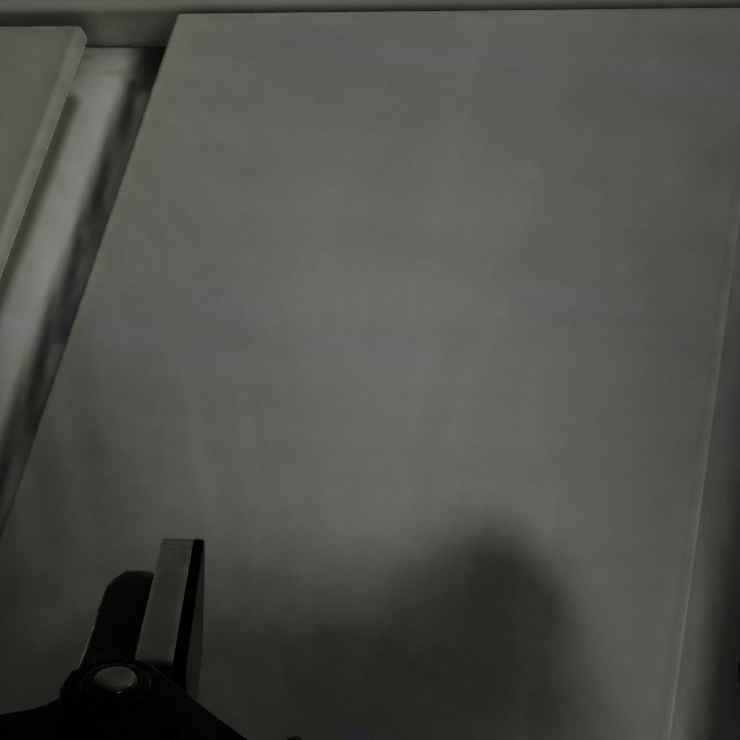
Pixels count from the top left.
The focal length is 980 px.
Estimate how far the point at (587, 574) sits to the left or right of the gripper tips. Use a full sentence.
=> Measured sideways from the fingers, the position of the point at (587, 574) is 34 mm to the right.
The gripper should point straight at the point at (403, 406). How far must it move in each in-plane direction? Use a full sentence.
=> In the plane normal to the approach direction, the tool must move to align with the point at (403, 406) by 0 mm to the left and 9 mm up.
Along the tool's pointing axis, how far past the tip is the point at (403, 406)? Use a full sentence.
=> To be level with the point at (403, 406), the gripper must still advance 64 mm.
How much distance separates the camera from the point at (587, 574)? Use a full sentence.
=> Along the camera's viewing axis, the point at (587, 574) is 199 mm out.
